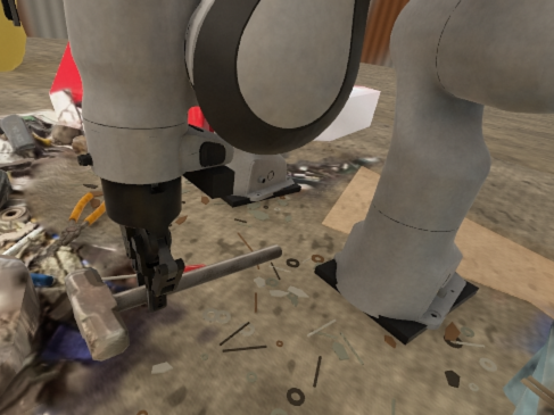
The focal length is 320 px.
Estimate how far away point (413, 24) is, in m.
0.352
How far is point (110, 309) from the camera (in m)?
0.341
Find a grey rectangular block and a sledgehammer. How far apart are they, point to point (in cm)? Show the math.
Grey rectangular block: at (23, 134), depth ≈ 74.6 cm
Sledgehammer: at (101, 337), depth ≈ 31.2 cm
Difference in the image plane ≈ 50.2 cm
Depth difference = 74.6 − 31.2 = 43.4 cm
Total distance = √(difference in the image plane² + depth difference²) = √(50.2² + 43.4²) = 66.4 cm
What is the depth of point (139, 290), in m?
0.380
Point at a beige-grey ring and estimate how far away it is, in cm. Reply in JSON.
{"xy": [17, 215], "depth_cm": 55.1}
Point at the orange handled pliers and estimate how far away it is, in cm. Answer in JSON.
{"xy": [65, 235], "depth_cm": 53.3}
